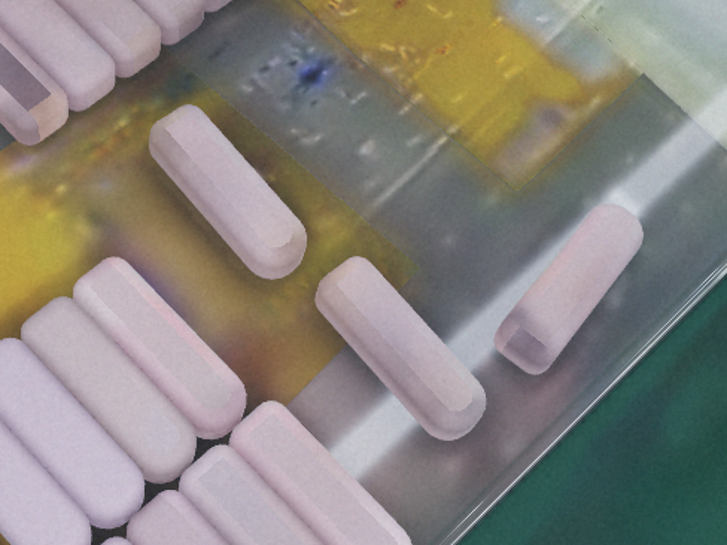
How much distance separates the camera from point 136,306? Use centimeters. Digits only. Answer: 62.9
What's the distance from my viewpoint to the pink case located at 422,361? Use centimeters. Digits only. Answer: 64.1
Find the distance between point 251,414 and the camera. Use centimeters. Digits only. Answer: 62.0
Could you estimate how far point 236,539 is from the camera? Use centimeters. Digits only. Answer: 59.5
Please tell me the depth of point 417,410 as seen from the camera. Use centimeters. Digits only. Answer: 64.1
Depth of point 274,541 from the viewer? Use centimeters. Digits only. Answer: 59.6
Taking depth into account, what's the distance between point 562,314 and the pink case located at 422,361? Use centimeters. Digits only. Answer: 7.3
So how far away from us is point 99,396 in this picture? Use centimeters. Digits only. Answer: 60.9
